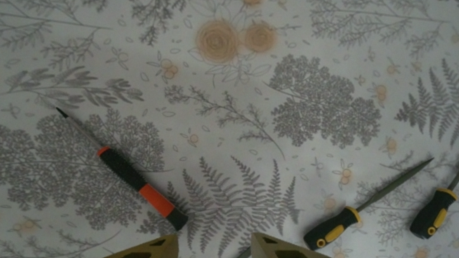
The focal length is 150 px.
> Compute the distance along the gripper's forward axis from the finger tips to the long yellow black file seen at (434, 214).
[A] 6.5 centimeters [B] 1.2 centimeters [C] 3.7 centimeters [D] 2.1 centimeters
[A] 6.5 centimeters
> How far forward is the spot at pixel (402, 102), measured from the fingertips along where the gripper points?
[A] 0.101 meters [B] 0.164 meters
[A] 0.101 meters
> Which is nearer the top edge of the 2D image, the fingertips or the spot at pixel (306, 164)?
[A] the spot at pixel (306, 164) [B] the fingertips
[A] the spot at pixel (306, 164)
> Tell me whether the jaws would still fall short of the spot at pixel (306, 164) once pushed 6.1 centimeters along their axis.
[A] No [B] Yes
[B] Yes
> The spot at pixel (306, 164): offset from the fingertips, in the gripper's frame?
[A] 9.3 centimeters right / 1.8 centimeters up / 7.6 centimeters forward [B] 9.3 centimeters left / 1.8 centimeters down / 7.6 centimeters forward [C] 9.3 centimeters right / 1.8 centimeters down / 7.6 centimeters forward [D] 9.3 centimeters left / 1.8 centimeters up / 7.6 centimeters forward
[A] 9.3 centimeters right / 1.8 centimeters up / 7.6 centimeters forward
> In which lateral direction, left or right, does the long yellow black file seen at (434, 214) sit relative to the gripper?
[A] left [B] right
[B] right
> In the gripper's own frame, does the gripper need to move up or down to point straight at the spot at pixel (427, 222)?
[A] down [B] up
[A] down
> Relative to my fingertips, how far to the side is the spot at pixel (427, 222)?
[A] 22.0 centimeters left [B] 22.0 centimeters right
[B] 22.0 centimeters right
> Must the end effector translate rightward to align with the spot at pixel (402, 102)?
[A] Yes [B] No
[A] Yes
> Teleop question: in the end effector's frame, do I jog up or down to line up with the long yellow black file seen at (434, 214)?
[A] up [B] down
[B] down
